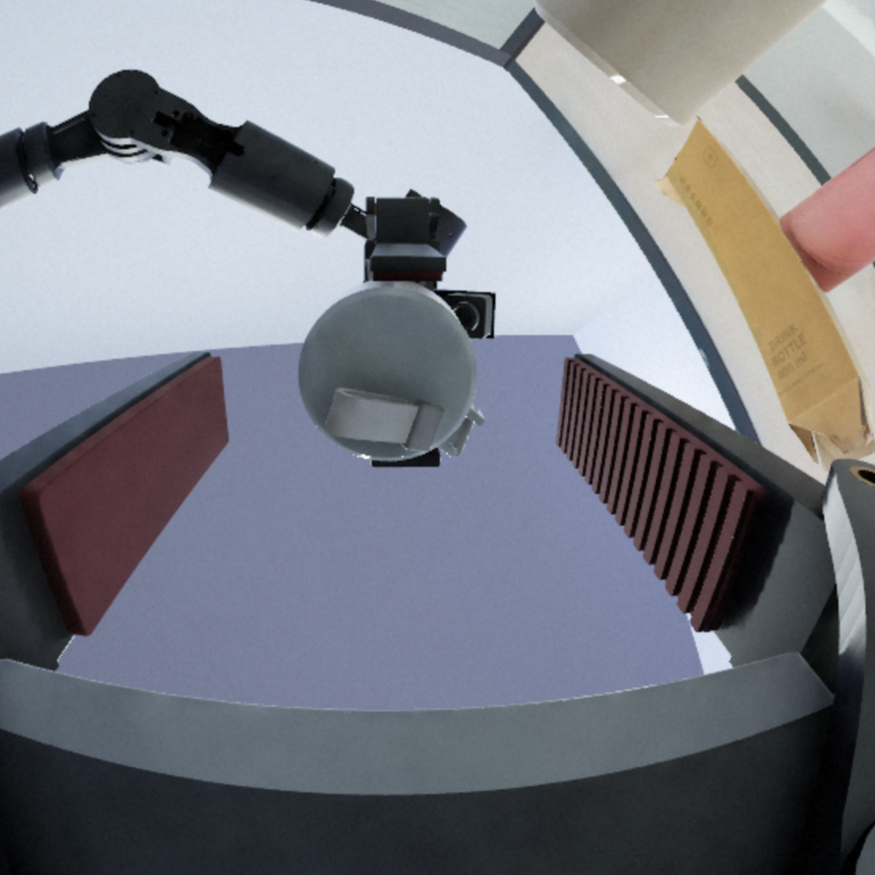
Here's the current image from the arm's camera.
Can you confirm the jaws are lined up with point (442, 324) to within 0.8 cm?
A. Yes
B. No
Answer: B
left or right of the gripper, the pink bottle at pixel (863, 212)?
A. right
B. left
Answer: A
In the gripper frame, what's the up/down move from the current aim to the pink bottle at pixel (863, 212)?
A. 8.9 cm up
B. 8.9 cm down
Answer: A
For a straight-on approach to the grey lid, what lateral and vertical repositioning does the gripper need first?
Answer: 1.0 cm to the left; 0.1 cm up
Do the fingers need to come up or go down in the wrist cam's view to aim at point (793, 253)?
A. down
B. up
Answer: B
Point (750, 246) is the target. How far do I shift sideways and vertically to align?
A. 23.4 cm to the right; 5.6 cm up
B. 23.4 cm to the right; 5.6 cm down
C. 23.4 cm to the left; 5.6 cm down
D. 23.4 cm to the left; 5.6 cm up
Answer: A
